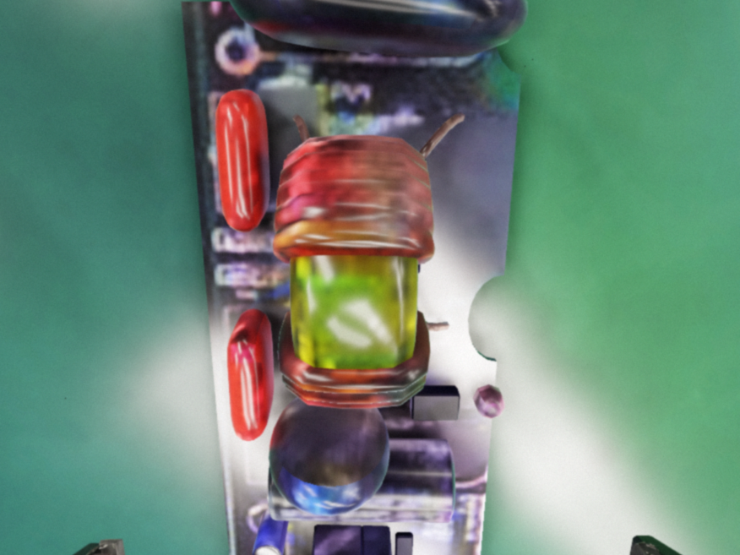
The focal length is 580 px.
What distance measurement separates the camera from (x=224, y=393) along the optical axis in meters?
0.127

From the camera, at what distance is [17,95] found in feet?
0.367

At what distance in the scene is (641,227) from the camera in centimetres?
12.4

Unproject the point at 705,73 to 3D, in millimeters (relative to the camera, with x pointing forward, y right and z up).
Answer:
(114, 66, 40)

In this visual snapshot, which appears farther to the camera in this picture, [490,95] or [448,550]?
[448,550]

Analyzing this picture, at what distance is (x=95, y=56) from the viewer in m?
0.110

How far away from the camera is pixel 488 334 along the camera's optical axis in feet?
0.427

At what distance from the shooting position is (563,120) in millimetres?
116

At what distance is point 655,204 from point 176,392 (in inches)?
4.45

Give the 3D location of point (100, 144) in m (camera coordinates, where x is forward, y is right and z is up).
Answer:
(0.115, -0.054, 0.027)

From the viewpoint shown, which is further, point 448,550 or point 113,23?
point 448,550

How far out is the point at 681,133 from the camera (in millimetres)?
118

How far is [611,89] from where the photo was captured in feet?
0.376

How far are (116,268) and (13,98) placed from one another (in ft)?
0.125

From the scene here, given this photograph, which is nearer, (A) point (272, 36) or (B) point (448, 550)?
(A) point (272, 36)

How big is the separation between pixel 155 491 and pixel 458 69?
0.391 ft

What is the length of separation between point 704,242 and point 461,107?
2.43 inches
